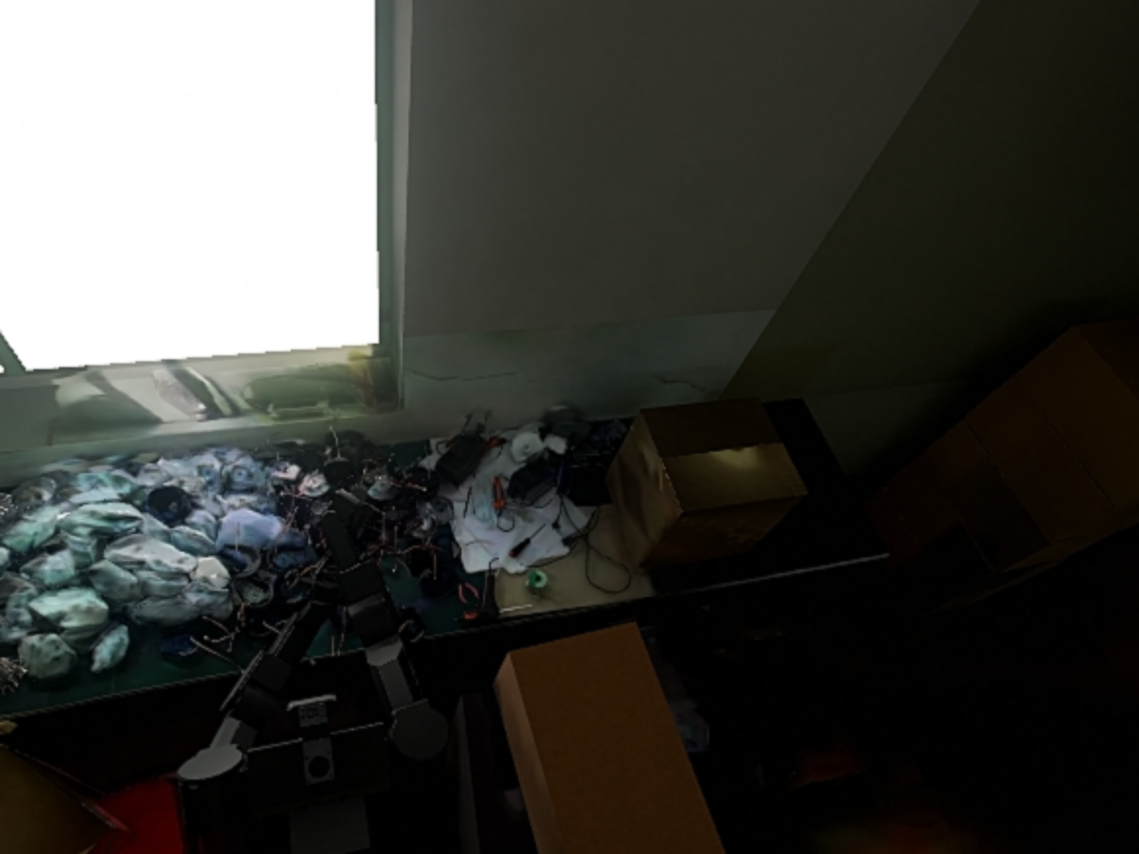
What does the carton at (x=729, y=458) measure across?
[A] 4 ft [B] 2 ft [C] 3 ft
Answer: B
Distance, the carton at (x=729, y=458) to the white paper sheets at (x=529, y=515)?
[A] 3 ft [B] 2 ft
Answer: B
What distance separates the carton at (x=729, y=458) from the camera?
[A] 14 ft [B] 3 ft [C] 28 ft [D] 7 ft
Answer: D
